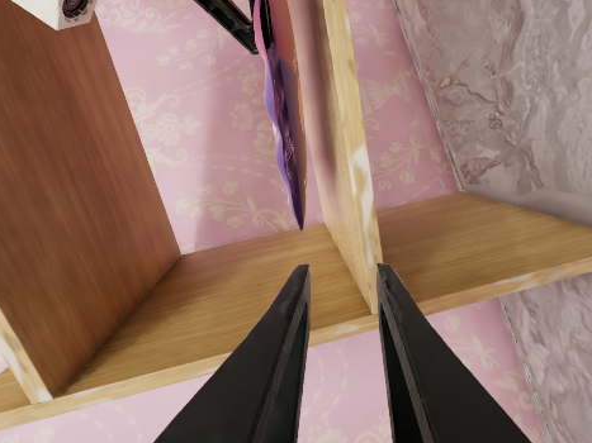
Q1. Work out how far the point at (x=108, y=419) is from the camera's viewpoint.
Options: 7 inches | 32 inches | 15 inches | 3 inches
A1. 15 inches

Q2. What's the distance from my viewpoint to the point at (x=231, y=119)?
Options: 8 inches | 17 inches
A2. 17 inches

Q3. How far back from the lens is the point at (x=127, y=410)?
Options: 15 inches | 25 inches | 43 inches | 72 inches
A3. 15 inches

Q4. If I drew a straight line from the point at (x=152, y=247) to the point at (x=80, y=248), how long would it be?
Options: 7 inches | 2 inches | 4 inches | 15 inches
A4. 4 inches

